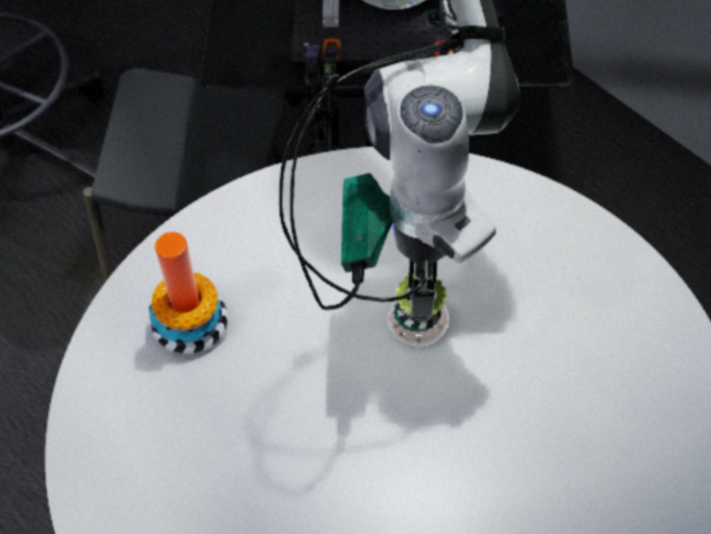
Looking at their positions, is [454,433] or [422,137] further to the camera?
[454,433]

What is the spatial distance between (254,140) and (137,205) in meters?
0.307

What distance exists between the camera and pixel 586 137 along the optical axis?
317.8 cm

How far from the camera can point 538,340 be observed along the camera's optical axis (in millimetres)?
1546

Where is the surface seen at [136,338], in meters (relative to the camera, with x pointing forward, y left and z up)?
(1.562, 0.303, -0.098)

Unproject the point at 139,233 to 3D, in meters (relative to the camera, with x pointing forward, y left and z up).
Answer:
(3.012, 0.575, 0.089)

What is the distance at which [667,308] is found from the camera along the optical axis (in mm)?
1573

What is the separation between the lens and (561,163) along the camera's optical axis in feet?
10.253

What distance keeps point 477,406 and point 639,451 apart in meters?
0.212

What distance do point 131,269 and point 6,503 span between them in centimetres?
117.9

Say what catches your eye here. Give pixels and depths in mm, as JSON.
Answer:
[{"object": "ring stacking rack", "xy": [175, 267], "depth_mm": 1421}, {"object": "clear ring", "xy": [428, 338], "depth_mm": 1529}, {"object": "orange yellow ring", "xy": [190, 318], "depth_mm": 1492}]

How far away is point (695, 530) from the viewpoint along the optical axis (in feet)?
4.538

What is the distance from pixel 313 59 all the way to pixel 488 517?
0.767m

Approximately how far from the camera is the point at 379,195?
1.385m

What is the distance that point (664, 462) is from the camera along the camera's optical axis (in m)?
1.437

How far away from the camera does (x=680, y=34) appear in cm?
292.6

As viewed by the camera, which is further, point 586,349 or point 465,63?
point 586,349

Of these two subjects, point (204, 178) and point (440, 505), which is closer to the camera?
point (440, 505)
